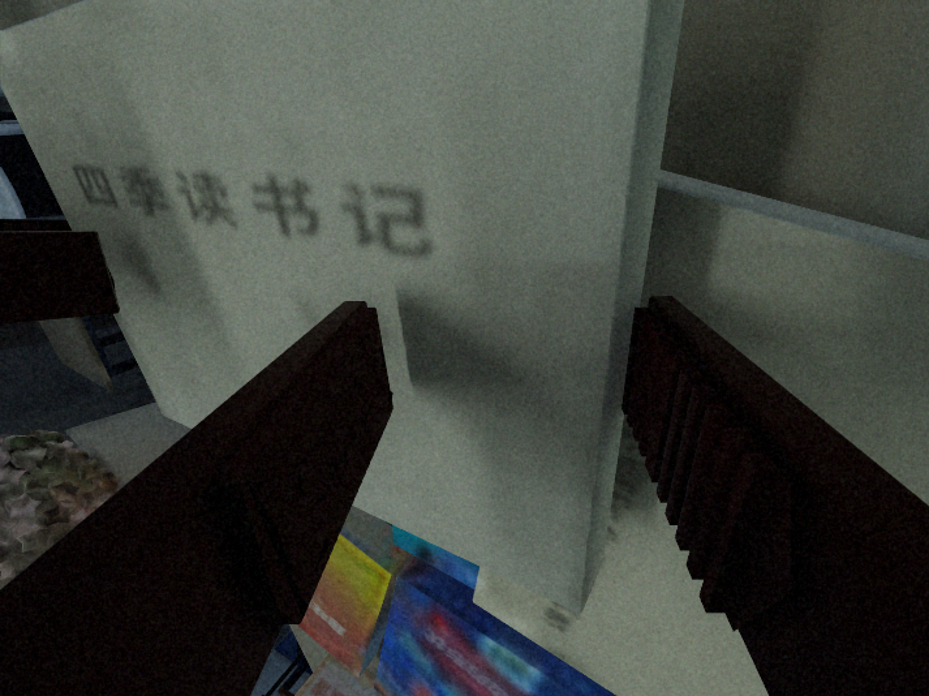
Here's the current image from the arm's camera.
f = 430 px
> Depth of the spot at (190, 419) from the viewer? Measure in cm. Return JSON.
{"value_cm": 16.8}
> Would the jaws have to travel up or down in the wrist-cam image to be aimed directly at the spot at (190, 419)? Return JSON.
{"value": "down"}
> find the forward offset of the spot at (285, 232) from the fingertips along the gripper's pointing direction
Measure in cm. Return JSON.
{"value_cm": 2.3}
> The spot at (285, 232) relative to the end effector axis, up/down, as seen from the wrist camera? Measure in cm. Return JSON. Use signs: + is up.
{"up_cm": 1.8}
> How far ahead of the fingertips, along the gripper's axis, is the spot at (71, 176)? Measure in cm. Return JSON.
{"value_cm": 6.7}
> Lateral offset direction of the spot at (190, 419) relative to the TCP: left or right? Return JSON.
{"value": "left"}
